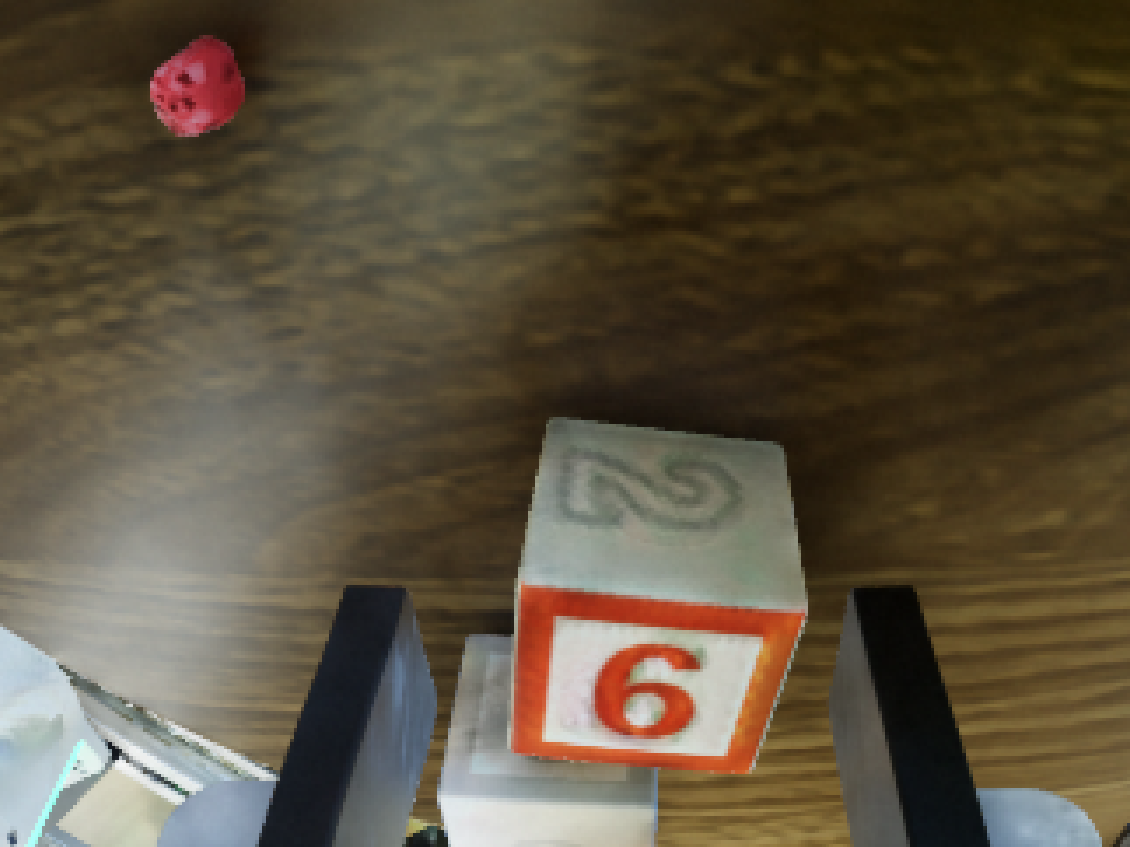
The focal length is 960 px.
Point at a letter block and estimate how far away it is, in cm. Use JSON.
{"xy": [669, 519], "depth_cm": 10.3}
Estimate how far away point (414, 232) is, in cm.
10.5
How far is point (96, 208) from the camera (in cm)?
10.2
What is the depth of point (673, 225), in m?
0.105
